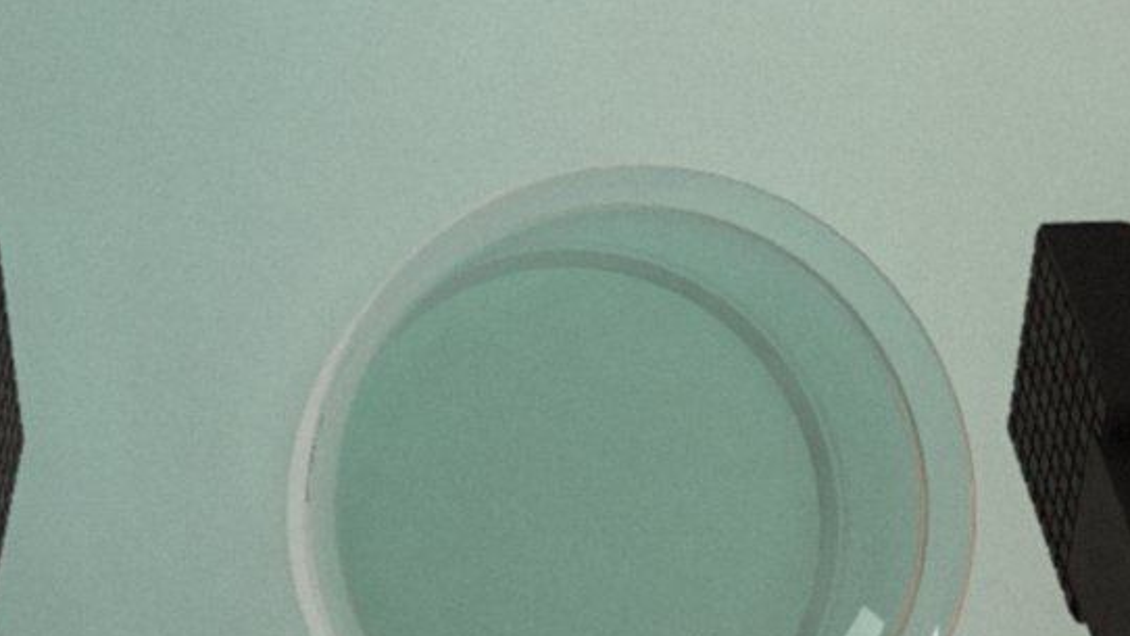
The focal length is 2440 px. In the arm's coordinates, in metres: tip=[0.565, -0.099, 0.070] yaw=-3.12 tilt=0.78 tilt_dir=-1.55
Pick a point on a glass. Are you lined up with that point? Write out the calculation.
Glass: pixel (714, 597)
Going straight down, the gripper lands at: (508, 377)
Error right in the image ≈ 0.015 m
Error up in the image ≈ -0.016 m
Image right, in the arm's axes = (cos(yaw), sin(yaw)) = (cos(-3.12), sin(-3.12)) = (-1.000, -0.022)
Image up, in the arm's axes = (-sin(yaw), cos(yaw)) = (0.022, -1.000)
Move = error right · image right + error up · image up = 0.015 · (-1.000, -0.022) + (-0.016) · (0.022, -1.000) = (-0.015, 0.016) m
Goal = tip + move = (0.565, -0.099) + (-0.015, 0.016) = (0.550, -0.083) m
Distance to move = √((-0.015)² + 0.016²) = 0.022 m
Lined up (within 0.02 m)? 0.022 ≥ 0.02, so no
